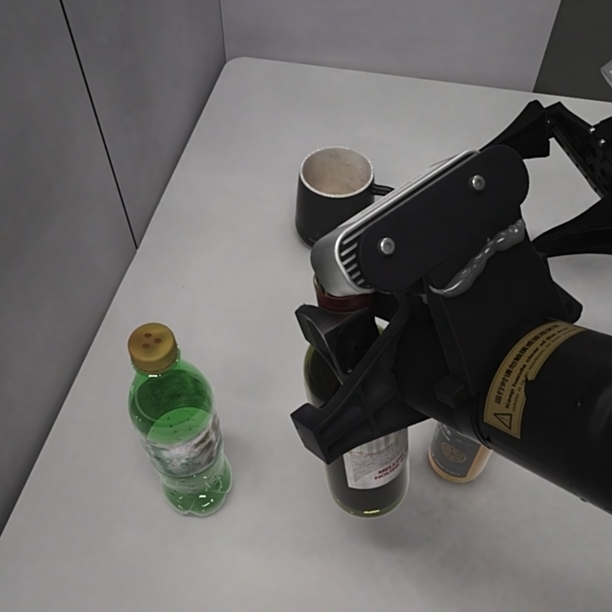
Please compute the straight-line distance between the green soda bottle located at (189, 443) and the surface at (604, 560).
~0.377 m
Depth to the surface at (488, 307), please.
~0.247 m
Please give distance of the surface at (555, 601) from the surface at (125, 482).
~0.391 m
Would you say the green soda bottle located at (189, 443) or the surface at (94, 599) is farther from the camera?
The surface at (94, 599)
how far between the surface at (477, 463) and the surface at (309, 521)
~0.158 m
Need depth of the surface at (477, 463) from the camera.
~0.595 m
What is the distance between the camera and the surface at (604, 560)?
~0.591 m
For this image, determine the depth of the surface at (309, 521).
~0.612 m
